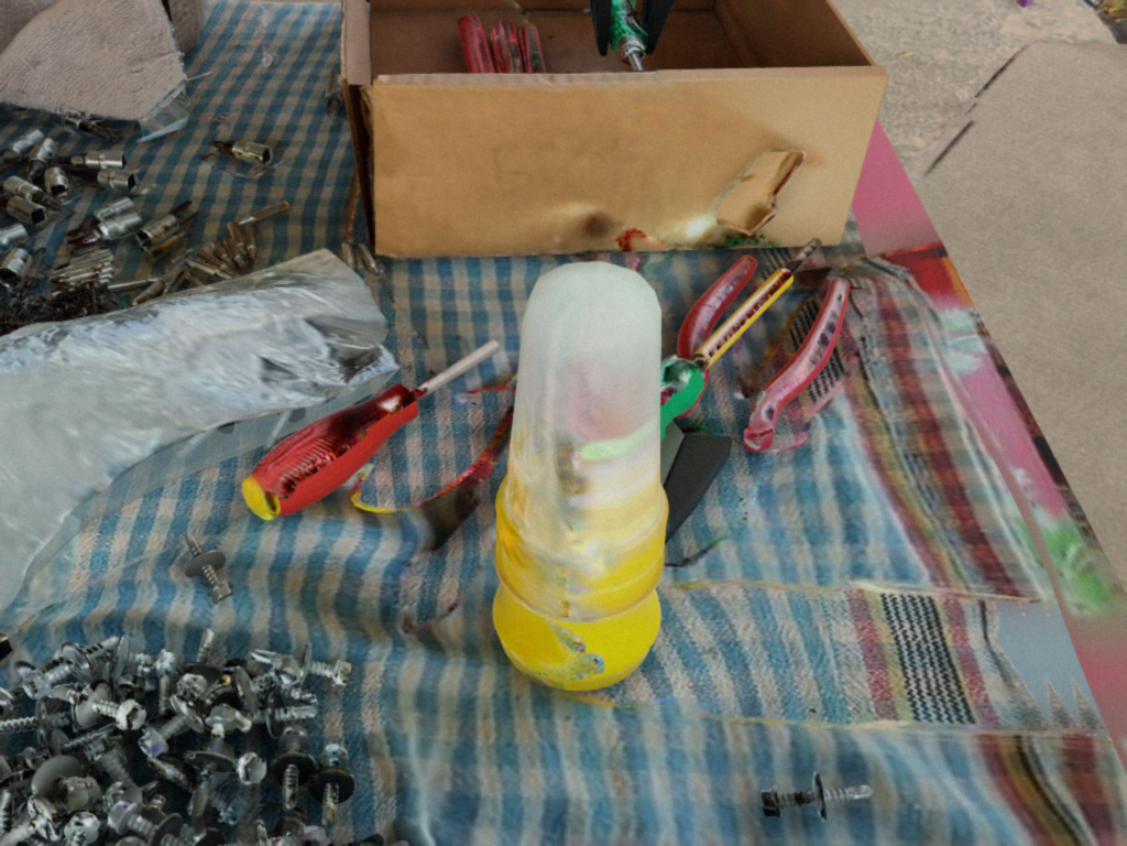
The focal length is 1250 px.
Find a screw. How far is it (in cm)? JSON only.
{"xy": [156, 741], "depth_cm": 34.9}
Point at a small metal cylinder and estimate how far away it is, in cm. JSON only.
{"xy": [9, 267], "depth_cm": 53.4}
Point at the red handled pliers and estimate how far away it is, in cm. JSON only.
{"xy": [778, 396], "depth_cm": 48.3}
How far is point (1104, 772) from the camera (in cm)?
37.0
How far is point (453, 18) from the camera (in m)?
0.753
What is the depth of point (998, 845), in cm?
35.2
